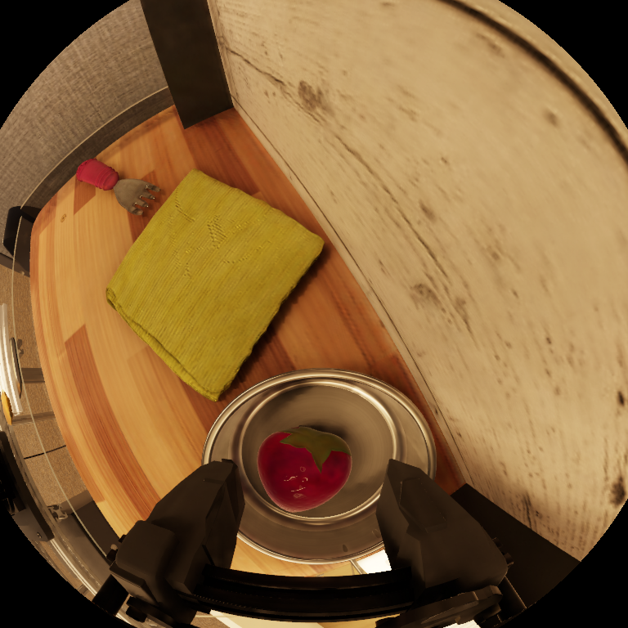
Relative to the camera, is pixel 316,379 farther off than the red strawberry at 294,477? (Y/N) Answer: Y
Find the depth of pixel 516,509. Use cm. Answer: 6.0 centimeters
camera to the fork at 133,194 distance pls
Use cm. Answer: 13.4 centimeters
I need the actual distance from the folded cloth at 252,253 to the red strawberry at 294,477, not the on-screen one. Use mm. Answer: 102 millimeters
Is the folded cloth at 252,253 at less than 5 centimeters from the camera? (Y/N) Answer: N
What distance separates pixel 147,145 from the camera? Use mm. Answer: 145 millimeters
